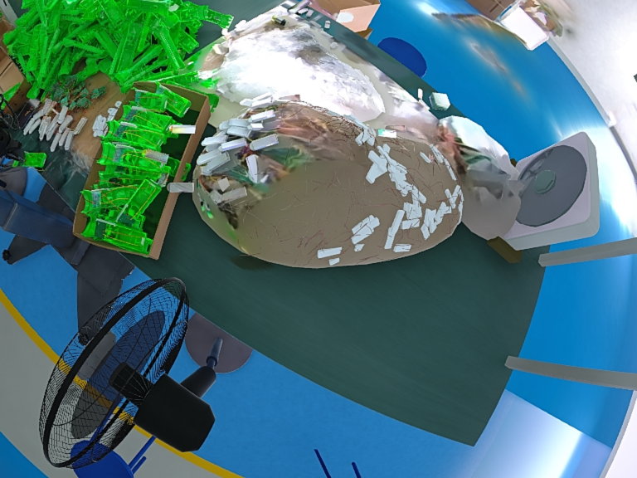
**Question:** depth of the standing fan at (101,363)
[1] 30.8 centimeters
[2] 61.7 centimeters
**Answer:** [1] 30.8 centimeters

**Question:** In terms of distance from the camera, does the green housing at (109,156) exceed the spot at (384,258)?
[1] Yes
[2] No
**Answer:** [2] No

**Question:** Please report the distance between the lens and the spot at (428,418).
[1] 73.2 centimeters
[2] 122.5 centimeters
**Answer:** [1] 73.2 centimeters

**Question:** What's the depth to the spot at (216,218)?
[1] 60.9 centimeters
[2] 28.0 centimeters
**Answer:** [1] 60.9 centimeters

**Question:** Say which is more distant from the camera: the spot at (323,58) or the spot at (354,171).
[1] the spot at (354,171)
[2] the spot at (323,58)
**Answer:** [2] the spot at (323,58)

